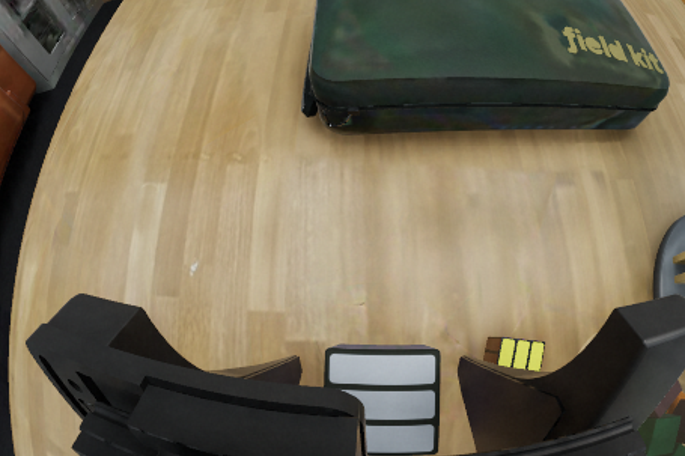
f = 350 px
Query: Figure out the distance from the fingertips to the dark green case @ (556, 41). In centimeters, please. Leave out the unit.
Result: 23.5
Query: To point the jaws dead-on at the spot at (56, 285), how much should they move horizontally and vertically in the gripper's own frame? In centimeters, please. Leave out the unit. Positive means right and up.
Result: [-28.9, -3.5]
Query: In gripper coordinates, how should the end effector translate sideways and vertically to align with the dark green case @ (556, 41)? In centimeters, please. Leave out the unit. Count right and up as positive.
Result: [12.5, 14.8]
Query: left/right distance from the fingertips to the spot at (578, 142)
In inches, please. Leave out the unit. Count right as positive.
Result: 6.6
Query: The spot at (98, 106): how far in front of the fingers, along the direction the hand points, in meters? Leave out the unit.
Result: 0.190
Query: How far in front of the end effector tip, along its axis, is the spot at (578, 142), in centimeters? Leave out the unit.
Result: 15.2
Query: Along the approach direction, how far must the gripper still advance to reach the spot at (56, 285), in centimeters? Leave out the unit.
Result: 5.3
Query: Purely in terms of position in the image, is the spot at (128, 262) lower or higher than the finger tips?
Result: higher
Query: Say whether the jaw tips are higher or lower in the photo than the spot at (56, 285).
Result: lower
